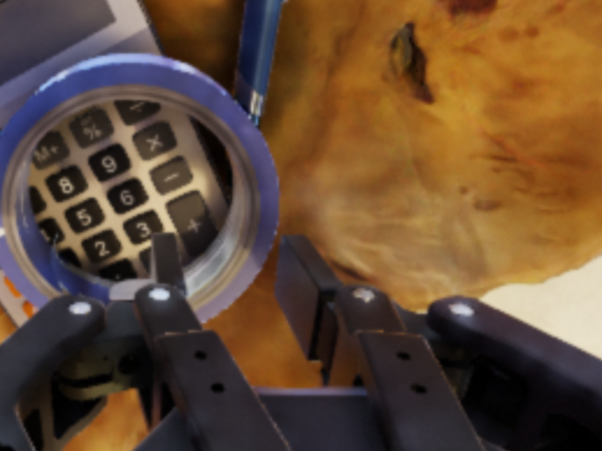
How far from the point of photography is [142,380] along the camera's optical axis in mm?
116

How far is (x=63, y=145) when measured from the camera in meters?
0.173

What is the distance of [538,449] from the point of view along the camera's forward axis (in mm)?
122

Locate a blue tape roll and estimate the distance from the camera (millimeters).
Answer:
(184, 91), 155 millimeters

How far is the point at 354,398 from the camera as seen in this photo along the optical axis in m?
0.100

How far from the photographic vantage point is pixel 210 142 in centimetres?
21.1

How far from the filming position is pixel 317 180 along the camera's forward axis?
8.35 inches

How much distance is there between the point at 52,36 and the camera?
15.9 centimetres

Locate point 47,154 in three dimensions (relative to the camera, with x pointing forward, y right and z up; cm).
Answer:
(17.2, -8.9, 2.5)

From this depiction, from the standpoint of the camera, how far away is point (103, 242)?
0.624 ft
